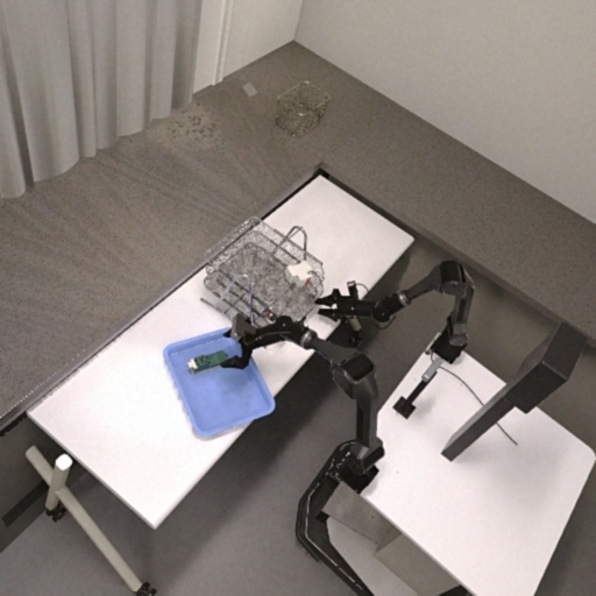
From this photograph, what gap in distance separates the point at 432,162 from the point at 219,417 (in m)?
1.503

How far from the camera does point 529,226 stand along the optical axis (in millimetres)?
2445

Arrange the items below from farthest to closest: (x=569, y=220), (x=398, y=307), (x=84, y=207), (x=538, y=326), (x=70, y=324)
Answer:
(x=569, y=220) → (x=538, y=326) → (x=84, y=207) → (x=398, y=307) → (x=70, y=324)

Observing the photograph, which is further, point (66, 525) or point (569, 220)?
point (569, 220)

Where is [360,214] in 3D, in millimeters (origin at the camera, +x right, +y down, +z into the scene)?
(254, -340, 2390)

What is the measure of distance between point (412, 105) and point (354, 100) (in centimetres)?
28.9

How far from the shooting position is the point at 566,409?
2.525m

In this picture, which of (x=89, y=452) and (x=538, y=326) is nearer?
(x=89, y=452)

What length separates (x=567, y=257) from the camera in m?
2.381

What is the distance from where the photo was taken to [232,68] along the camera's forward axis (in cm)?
258.7

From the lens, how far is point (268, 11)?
2.553 m

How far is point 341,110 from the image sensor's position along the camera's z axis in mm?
2636

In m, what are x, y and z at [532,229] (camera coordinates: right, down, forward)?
(0.976, -0.283, 2.437)

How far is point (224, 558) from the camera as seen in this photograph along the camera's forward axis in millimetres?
2236

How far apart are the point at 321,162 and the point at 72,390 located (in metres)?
1.323

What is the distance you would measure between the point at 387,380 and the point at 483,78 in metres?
1.441

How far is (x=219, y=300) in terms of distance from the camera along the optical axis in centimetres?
188.7
